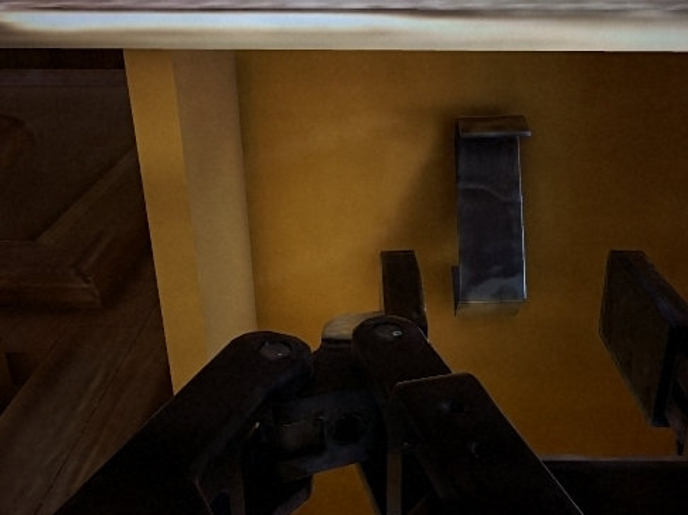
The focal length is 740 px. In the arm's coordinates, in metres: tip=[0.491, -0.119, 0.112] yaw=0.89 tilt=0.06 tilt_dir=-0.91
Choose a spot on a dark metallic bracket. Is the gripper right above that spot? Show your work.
Dark metallic bracket: pixel (494, 186)
Spot straight below the gripper: (457, 133)
Error right in the picture ≈ 0.014 m
Error up in the picture ≈ -0.018 m
Picture right, in the arm's axes = (cos(yaw), sin(yaw)) = (cos(0.89), sin(0.89)) = (0.629, 0.777)
Picture up, in the arm's axes = (-sin(yaw), cos(yaw)) = (-0.777, 0.629)
Move = error right × picture right + error up × picture up = 0.014 × (0.629, 0.777) + (-0.018) × (-0.777, 0.629) = (0.023, 0.000) m
New position = tip + move = (0.491, -0.119) + (0.023, 0.000) = (0.514, -0.119) m
Length of the move = √(0.023² + 0.000²) = 0.023 m
Lined up (within 0.02 m)? 0.023 ≥ 0.02, so no
